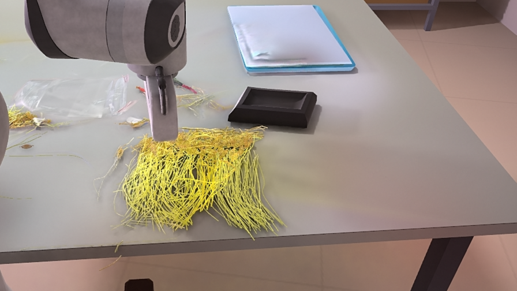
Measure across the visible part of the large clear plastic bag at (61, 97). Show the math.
Real span ≈ 20.9 cm
Edges: (11, 100), (126, 95)
Span in pixels = sqrt((126 - 11)^2 + (100 - 95)^2) = 115 px
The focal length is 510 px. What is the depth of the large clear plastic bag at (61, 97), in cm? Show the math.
Depth = focal length * real span / span in pixels = 510 * 20.9 / 115 = 92.7 cm
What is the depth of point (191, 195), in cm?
75.3
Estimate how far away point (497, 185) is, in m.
0.80
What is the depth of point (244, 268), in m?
1.57
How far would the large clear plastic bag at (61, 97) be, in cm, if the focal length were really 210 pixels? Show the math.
Depth = focal length * real span / span in pixels = 210 * 20.9 / 115 = 38.2 cm
